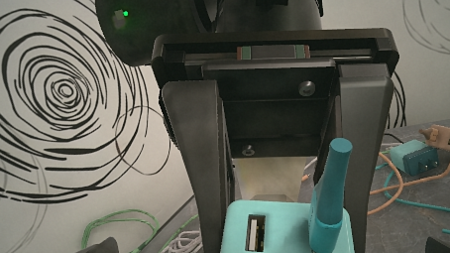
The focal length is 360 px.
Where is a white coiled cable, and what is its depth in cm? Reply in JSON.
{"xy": [197, 241], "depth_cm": 43.9}
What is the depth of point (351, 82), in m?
0.13
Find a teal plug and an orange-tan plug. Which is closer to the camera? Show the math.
Teal plug: pixel (273, 247), depth ≈ 10.5 cm
Orange-tan plug: pixel (435, 138), depth ≈ 42.5 cm
Compare the depths: 10.5 < 42.5
Closer to the camera: teal plug
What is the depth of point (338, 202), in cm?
8.9
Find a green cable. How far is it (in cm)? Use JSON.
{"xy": [83, 242], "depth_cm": 47.3}
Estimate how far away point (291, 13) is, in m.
0.16
